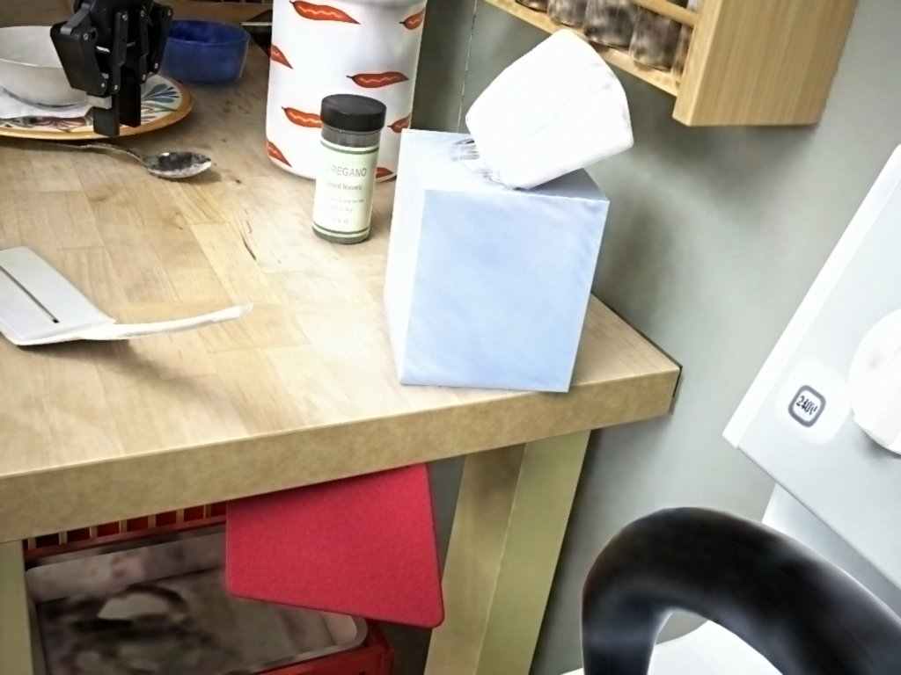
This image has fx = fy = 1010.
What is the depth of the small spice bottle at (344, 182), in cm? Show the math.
Real size ~ 9.3 cm
Edge pixels: (338, 243), (350, 130)
Size in the image = sqrt((350 - 338)**2 + (243 - 130)**2) = 114 px
Distance = focal length * real size / size in the image = 1010 * 9.3 / 114 = 82.4 cm
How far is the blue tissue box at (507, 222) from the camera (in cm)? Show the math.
Real size ~ 20.8 cm
Edge pixels: (489, 388), (527, 53)
Size in the image = sqrt((527 - 489)**2 + (388 - 53)**2) = 337 px
Distance = focal length * real size / size in the image = 1010 * 20.8 / 337 = 62.3 cm
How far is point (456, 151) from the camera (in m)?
0.638
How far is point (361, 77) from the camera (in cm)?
87.4
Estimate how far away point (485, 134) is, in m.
0.608
